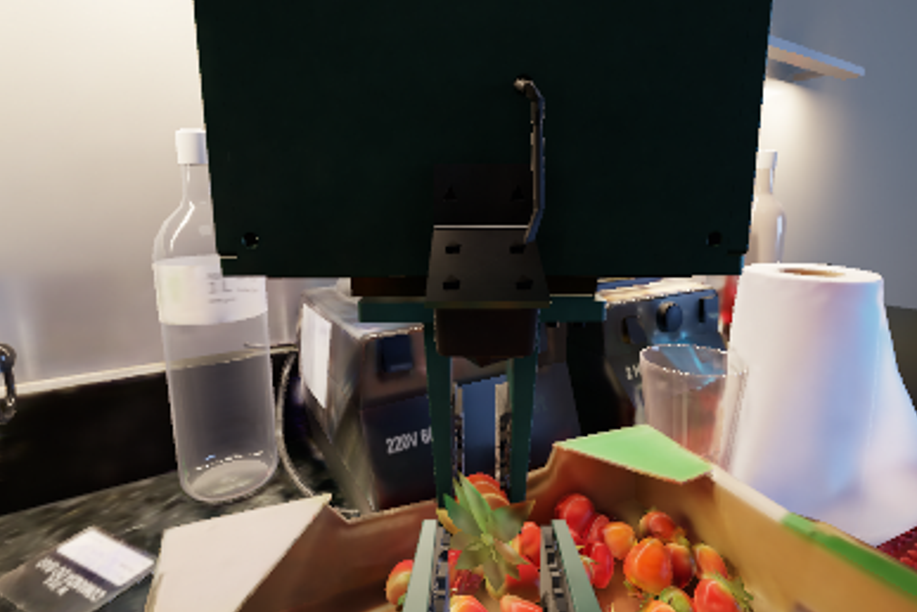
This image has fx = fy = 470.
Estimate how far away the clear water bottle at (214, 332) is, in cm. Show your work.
Physical span ≈ 28.1 cm
Edges: (196, 163), (233, 497)
Span in pixels = √((233 - 196)² + (497 - 163)²) = 336 px
Depth = focal length × physical span / span in pixels = 470 × 28.1 / 336 = 39.3 cm
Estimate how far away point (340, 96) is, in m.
0.12
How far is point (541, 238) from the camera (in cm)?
13.2
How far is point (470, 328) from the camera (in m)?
0.11
